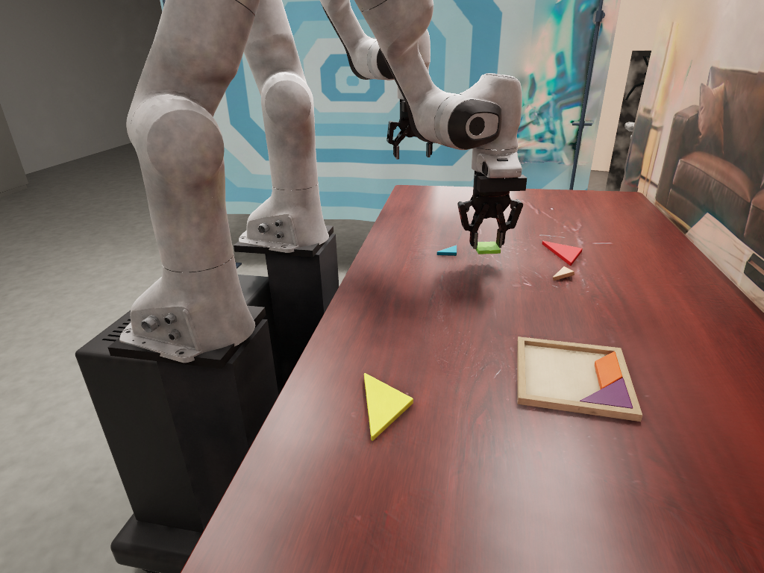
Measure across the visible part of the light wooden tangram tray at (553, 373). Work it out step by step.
True size ≈ 16.1 cm
Opposite edges: (517, 372), (632, 385)
Size in the image = sqrt((632 - 517)^2 + (385 - 372)^2) = 116 px
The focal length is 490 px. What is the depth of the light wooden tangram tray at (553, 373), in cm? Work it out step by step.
Distance from the camera = focal length * true size / size in the image = 490 * 16.1 / 116 = 68.0 cm
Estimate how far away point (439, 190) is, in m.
1.632
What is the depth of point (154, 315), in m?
0.788
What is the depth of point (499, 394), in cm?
70.5
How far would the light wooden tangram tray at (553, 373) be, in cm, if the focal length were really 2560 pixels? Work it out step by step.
Distance from the camera = focal length * true size / size in the image = 2560 * 16.1 / 116 = 355.3 cm
